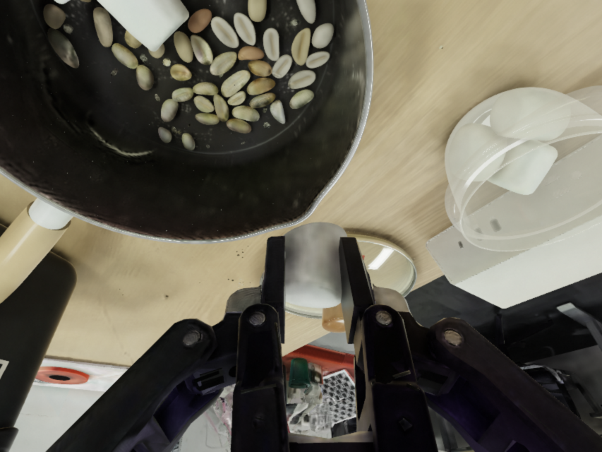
Not the pixel distance, the real one: how far is the red ring located at (48, 376) from the point at (465, 406)? Use cm. Return JSON. Answer: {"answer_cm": 76.9}
does the camera sit more than 14 cm from the small clear container located at (588, 138)
Return JSON. Answer: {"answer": true}
Depth to the red ring located at (48, 376), please. Use cm. Return JSON. Answer: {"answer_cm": 59.5}
I'm trying to tell which is farther from the camera, the peanut located at (226, 62) or the point at (465, 406). Return JSON. Answer: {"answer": "peanut located at (226, 62)"}
Camera-to-point at (39, 220) range? Use cm. Return JSON. Answer: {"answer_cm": 16.6}
Find the distance between the peanut located at (226, 62) and the small clear container located at (588, 138). Use cm. Return JSON. Answer: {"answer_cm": 21.0}
distance camera the point at (519, 409)
Use cm. Return JSON. Answer: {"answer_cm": 7.4}
What is the depth value of the point at (243, 424)? Use cm. Return JSON. Answer: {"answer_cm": 6.6}
